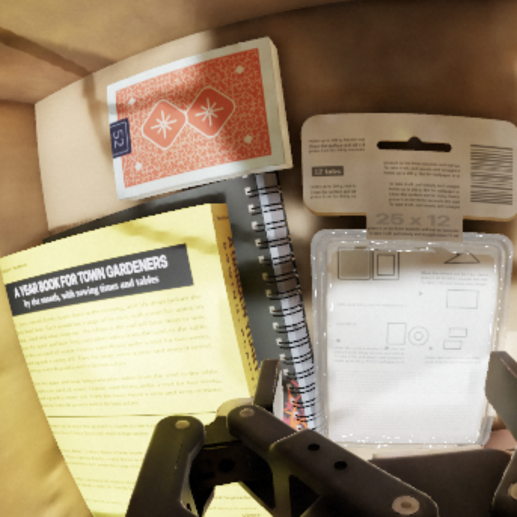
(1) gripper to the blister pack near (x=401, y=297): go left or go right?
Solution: Right
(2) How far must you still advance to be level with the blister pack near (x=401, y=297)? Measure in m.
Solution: 0.02 meters
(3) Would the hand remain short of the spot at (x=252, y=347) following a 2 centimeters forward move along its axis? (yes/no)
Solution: Yes
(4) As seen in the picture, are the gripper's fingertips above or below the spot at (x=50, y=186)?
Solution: Below
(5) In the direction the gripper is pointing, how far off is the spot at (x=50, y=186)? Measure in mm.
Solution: 72 millimeters
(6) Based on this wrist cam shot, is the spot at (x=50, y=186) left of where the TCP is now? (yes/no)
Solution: Yes
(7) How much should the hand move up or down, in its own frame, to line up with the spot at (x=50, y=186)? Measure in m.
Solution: 0.09 meters up
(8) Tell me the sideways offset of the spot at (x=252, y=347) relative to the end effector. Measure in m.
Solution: 0.06 meters to the left
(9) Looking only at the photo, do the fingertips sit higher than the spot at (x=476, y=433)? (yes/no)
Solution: Yes
